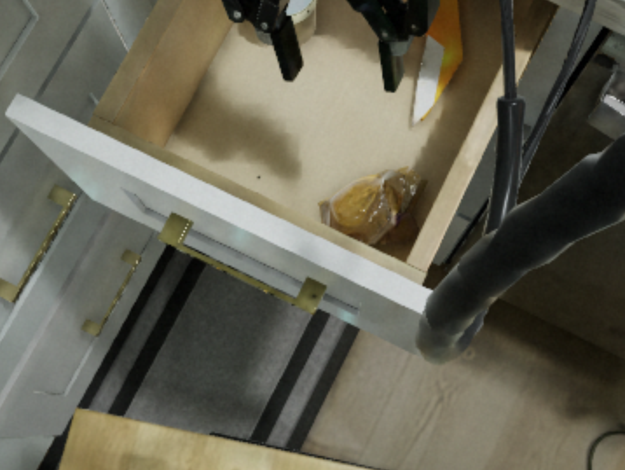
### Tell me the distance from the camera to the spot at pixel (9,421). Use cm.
95 centimetres.

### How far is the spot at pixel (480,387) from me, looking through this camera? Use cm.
It's roughly 127 centimetres from the lens.

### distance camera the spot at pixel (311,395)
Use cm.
About 127 centimetres from the camera.

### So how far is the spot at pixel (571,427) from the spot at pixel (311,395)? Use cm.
Estimated: 52 centimetres.

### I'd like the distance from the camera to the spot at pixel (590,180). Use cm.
Close to 10 centimetres.

